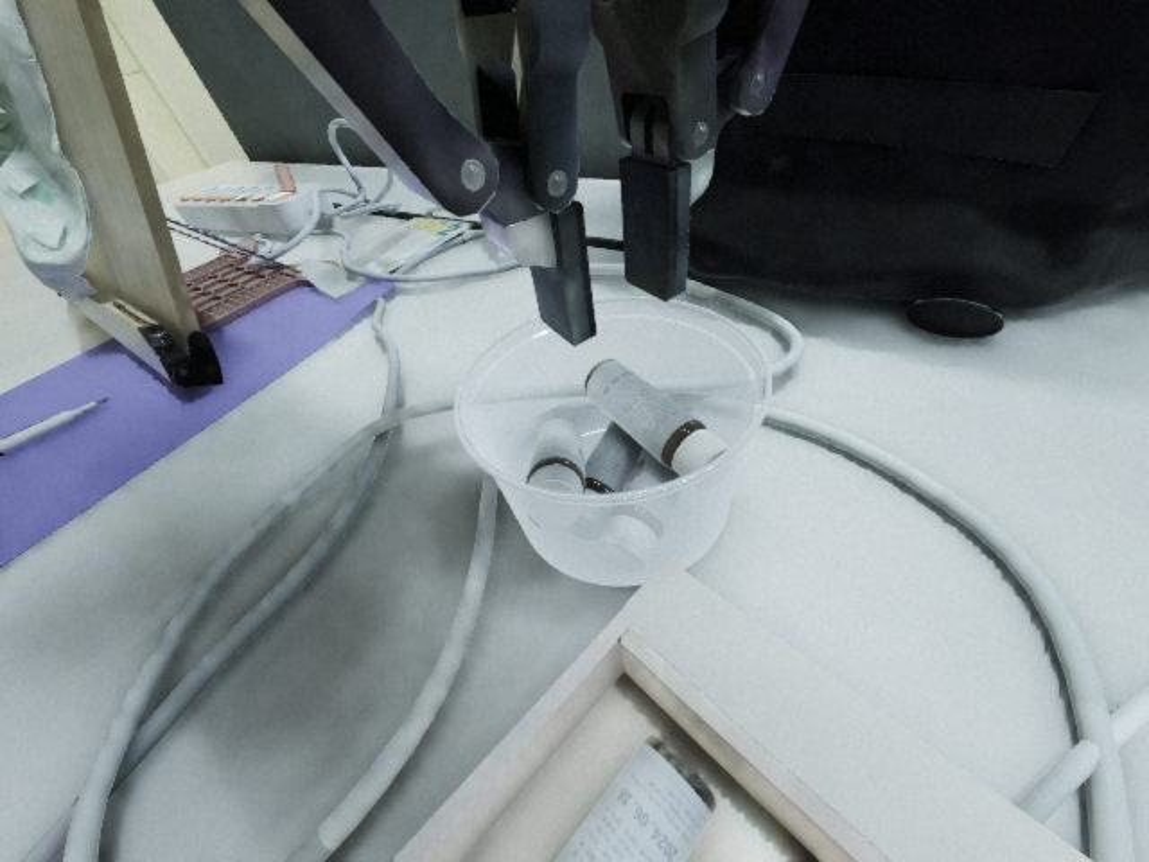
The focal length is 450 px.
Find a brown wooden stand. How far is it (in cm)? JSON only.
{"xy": [146, 304], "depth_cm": 36.2}
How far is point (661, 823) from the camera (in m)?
0.11
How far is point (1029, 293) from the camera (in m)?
0.25
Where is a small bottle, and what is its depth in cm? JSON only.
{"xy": [657, 426], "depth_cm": 18.3}
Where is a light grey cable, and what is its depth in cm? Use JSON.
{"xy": [225, 654], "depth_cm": 18.5}
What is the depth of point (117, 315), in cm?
36.0
